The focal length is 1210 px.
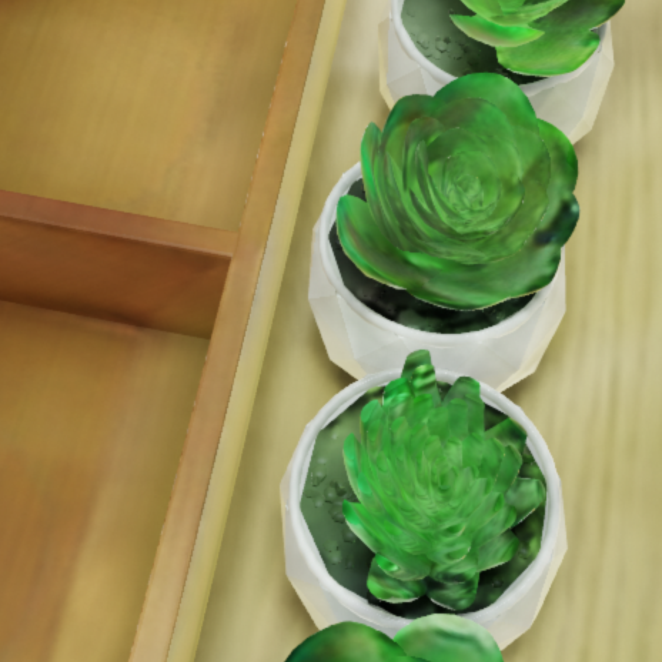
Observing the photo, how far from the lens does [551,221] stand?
271mm

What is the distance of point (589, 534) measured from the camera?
0.973ft

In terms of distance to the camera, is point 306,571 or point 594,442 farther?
point 594,442

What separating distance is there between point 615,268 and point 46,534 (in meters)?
0.164

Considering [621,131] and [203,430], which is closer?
[203,430]

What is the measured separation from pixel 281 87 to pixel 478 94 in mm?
48

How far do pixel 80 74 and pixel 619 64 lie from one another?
0.159 metres

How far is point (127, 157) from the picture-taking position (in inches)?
13.04

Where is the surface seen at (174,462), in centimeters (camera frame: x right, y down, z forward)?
(-3.8, 3.2, 29.4)

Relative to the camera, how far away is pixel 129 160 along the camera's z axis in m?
0.331

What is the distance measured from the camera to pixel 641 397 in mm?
313

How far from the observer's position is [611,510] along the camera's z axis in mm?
299

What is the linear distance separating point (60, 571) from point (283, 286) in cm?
9.3

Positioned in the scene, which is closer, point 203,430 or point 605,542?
point 203,430

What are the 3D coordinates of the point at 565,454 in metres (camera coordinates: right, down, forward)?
(0.059, 0.031, 0.305)

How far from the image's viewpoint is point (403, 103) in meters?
0.260

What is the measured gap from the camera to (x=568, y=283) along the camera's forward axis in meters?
0.327
